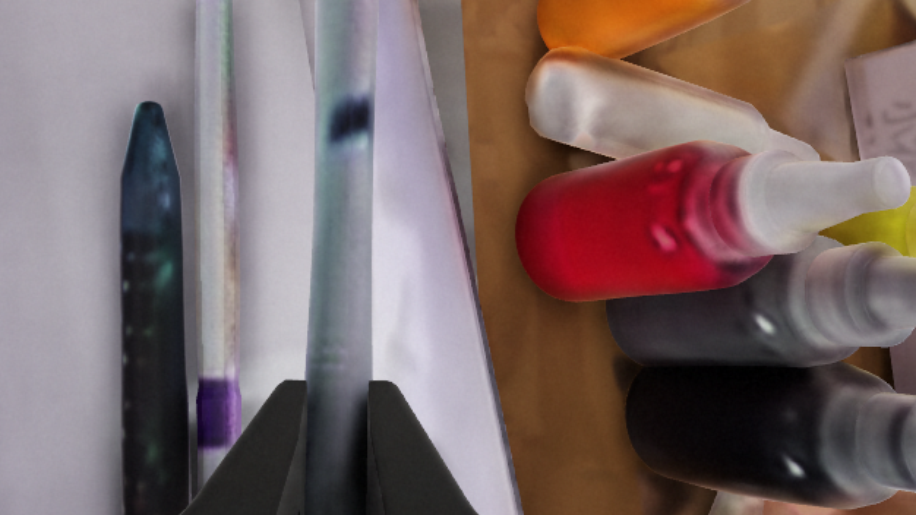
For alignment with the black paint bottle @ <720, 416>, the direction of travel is right.
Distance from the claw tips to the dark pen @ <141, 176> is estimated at 4.2 in.
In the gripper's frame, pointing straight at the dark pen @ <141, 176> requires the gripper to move down.
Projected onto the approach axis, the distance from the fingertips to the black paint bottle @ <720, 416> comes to 3.5 in.
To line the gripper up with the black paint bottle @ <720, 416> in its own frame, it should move 3.5 in to the right and 3.1 in down.
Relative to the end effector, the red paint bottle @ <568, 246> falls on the right.
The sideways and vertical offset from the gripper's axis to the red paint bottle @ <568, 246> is 2.1 in to the right and 1.9 in down.
